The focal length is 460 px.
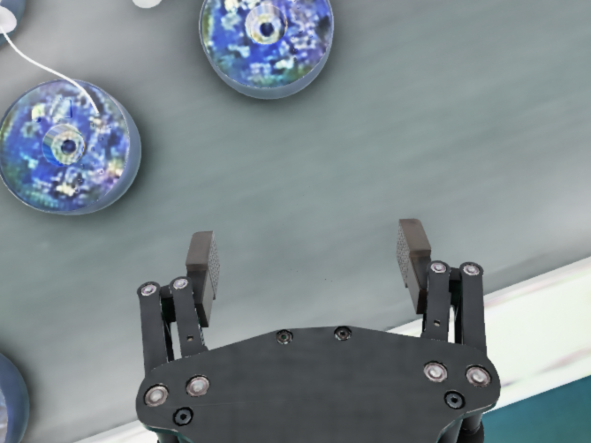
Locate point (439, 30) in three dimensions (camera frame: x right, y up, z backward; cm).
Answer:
(7.6, 10.1, -23.9)

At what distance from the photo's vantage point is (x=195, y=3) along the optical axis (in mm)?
242

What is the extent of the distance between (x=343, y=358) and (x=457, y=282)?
0.171 ft

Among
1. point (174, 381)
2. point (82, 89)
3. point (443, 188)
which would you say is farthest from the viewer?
point (443, 188)

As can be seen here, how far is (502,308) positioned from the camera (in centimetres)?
21.9

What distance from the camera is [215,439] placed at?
0.349 feet

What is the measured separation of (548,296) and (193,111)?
0.198 m

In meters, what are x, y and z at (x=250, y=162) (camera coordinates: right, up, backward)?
(-0.023, 0.030, -0.237)

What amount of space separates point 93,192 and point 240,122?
8.0cm

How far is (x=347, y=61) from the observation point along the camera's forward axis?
23.9cm

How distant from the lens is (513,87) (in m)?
0.237

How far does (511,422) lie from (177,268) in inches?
6.96

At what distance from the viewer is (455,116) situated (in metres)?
0.237

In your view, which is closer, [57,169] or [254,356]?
[254,356]

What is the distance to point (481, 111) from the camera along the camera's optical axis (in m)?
0.237

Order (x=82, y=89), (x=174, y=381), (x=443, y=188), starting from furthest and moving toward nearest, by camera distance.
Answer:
(x=443, y=188), (x=82, y=89), (x=174, y=381)

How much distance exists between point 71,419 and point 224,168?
146 millimetres

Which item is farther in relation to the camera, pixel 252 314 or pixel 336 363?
pixel 252 314

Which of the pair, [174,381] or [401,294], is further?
[401,294]

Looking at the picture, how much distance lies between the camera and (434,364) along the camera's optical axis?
0.119 metres

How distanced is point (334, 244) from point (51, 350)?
0.497 ft

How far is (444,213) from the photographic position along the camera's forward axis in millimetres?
234

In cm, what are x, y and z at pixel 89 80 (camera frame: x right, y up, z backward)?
(-10.8, 7.4, -24.1)
